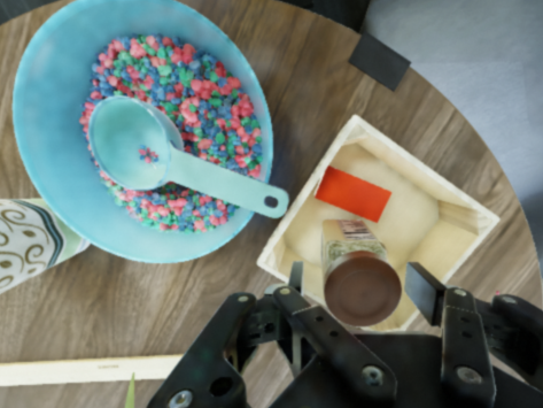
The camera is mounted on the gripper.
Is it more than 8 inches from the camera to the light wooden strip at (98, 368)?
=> Yes.
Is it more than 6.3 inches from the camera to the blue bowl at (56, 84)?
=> Yes.
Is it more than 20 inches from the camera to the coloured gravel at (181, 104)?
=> No.
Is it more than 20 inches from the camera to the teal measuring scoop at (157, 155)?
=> No.
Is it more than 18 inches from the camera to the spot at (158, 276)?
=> No.
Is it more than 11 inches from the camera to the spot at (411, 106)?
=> No.
